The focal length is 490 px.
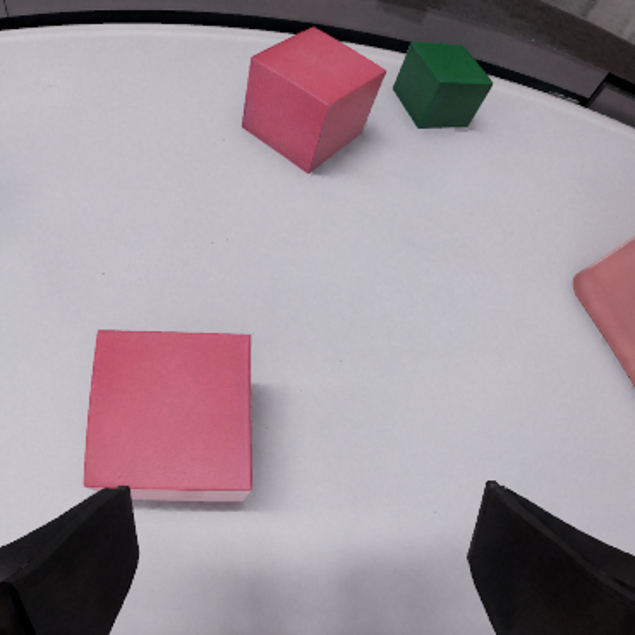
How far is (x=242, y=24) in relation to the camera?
38.7 cm

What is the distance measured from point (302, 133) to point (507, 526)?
247 mm

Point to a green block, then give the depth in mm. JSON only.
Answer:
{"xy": [428, 71], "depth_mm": 313}

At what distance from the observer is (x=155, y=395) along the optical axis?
170 millimetres

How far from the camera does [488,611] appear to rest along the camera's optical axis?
0.322 feet

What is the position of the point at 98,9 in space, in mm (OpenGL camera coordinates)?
(-186, 268, -340)

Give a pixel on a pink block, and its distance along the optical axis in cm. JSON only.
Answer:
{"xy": [289, 112], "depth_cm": 27.5}

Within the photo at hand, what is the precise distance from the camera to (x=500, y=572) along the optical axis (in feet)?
0.312

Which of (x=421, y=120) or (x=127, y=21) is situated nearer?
(x=421, y=120)

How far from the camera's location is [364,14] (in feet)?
1.202

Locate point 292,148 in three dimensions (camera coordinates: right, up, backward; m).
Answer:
(-0.015, 0.106, -0.296)

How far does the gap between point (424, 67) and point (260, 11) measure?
0.155 m

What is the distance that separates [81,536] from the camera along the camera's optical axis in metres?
0.083

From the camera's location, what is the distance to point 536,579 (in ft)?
0.264

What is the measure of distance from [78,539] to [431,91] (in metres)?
0.335

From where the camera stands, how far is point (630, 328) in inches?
11.00

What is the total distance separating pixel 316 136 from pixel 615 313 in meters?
0.222

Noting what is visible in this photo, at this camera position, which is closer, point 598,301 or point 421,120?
point 598,301

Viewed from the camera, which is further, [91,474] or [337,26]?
[337,26]
